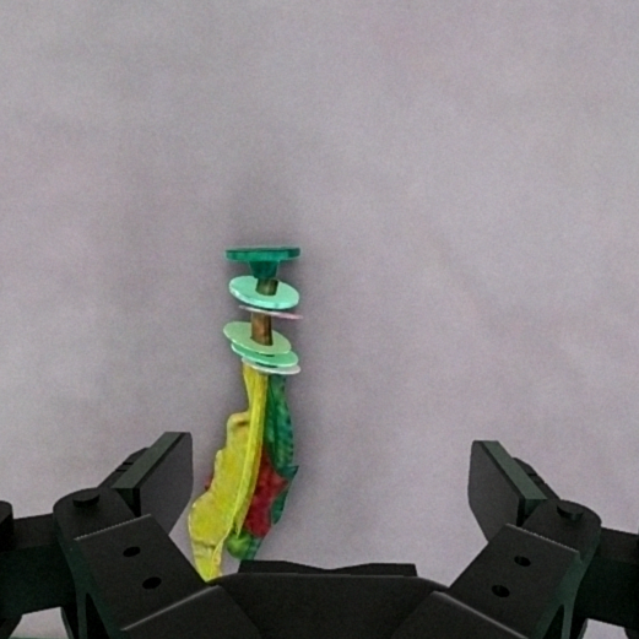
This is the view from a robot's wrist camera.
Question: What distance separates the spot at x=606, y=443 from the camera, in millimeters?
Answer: Depth: 265 mm.

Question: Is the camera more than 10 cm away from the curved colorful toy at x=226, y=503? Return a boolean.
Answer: true

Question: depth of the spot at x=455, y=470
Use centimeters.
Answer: The depth is 27.1 cm.

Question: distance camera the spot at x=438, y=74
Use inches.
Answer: Maybe 9.5 in.

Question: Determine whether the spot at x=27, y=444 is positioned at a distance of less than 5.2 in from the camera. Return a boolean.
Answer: false

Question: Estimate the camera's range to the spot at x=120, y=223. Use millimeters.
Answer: Its depth is about 259 mm.

